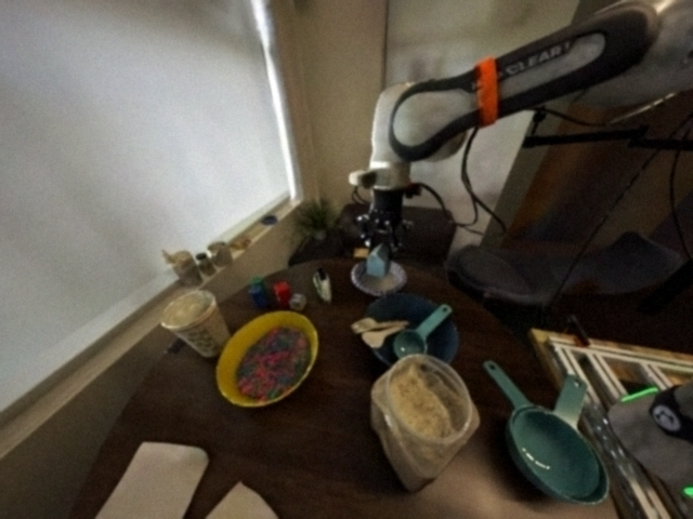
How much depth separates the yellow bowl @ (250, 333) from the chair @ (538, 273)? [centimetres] 109.2
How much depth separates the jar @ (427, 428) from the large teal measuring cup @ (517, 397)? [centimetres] 8.0
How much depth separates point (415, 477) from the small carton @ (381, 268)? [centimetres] 30.4
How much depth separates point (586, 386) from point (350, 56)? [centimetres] 105.9
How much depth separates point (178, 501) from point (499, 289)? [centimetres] 114.1
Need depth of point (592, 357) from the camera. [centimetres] 59.3
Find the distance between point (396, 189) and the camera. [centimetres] 44.4
